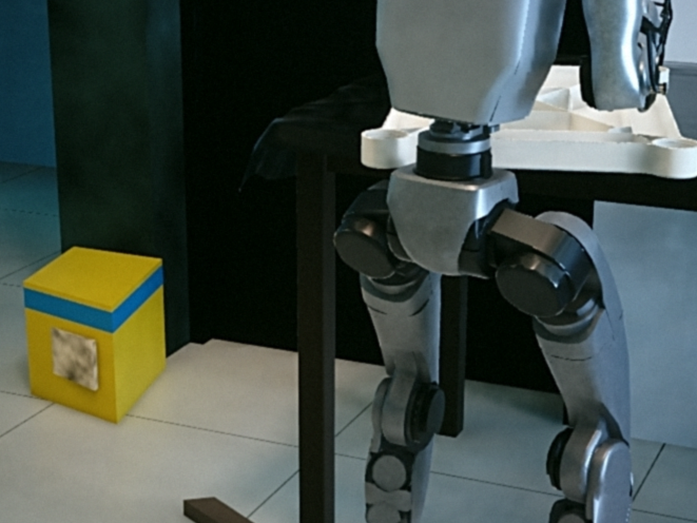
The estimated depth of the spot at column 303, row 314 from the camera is 2.22 meters.
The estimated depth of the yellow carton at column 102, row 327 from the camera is 2.89 meters.
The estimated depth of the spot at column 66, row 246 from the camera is 3.27 meters.
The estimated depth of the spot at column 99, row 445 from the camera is 2.84 meters.
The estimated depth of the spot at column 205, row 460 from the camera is 2.78 meters.
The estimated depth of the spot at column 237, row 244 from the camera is 3.29 meters.
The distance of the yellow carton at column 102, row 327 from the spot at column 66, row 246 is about 0.43 meters.
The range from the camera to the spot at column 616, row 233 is 2.79 meters.
